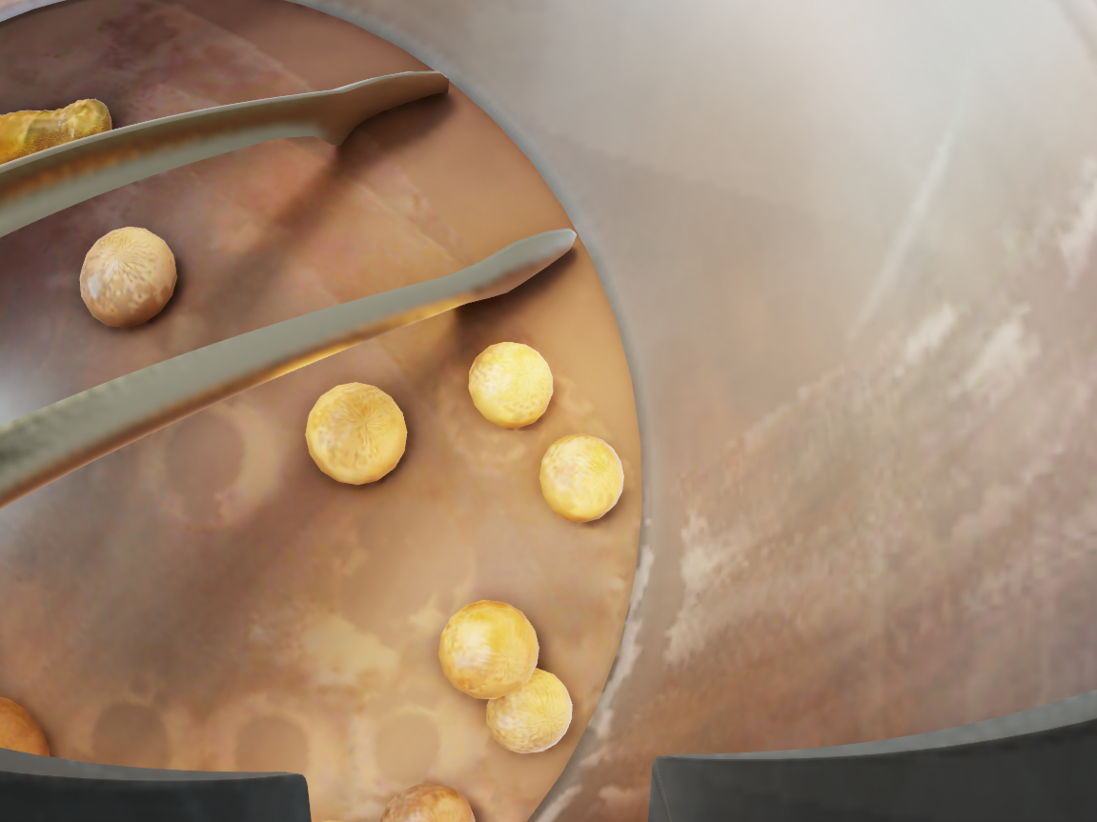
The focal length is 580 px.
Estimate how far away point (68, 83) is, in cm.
12.2
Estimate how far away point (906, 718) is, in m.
0.084
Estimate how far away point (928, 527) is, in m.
0.095
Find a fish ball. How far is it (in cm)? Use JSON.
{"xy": [499, 646], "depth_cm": 13.8}
